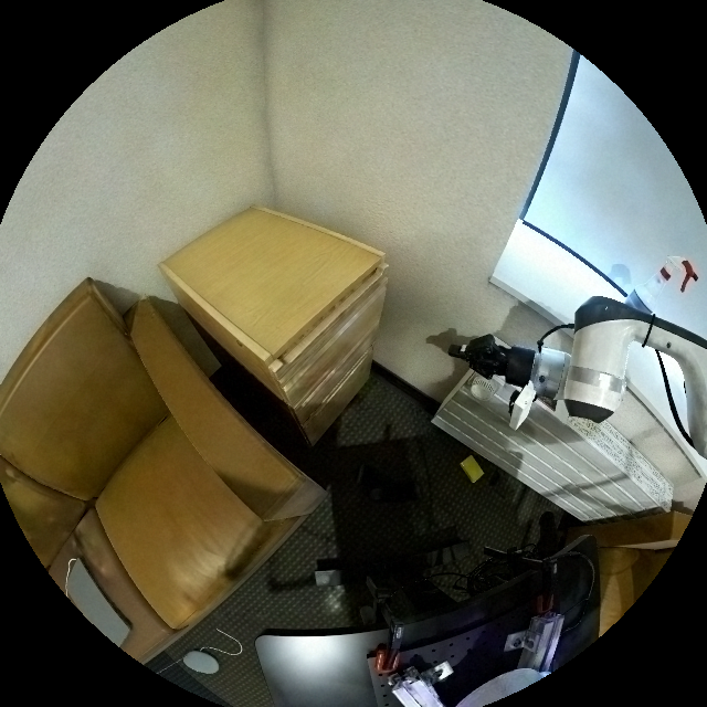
For this image, determine the depth of the dresser drawer at (308, 378). Measure in mm.
579

In this image, which is closer: point (524, 588) or point (445, 304)?
point (524, 588)

Find which of point (450, 94) and point (487, 413) lies farther from the camera.
point (487, 413)

How far do you reckon the dresser drawer at (308, 378) is from point (487, 413), in mm?
535

Next, the distance between point (450, 94) and point (449, 591). Measure in mm.
1555

